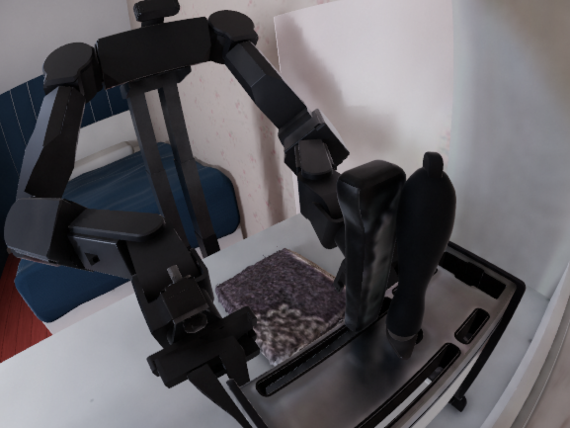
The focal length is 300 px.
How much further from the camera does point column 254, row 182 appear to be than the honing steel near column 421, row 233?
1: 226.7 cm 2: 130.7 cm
2: 130.7 cm

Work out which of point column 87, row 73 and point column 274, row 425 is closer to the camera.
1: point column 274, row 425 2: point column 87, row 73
1: point column 274, row 425

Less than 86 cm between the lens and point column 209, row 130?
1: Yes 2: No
2: No

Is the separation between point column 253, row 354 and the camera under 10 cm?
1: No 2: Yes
1: No

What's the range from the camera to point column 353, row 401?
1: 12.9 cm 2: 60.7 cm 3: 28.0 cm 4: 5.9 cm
1: 12.9 cm

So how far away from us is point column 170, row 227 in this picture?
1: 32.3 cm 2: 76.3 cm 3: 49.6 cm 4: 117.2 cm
1: 32.3 cm

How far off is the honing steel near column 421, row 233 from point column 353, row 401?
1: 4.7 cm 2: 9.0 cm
2: 9.0 cm

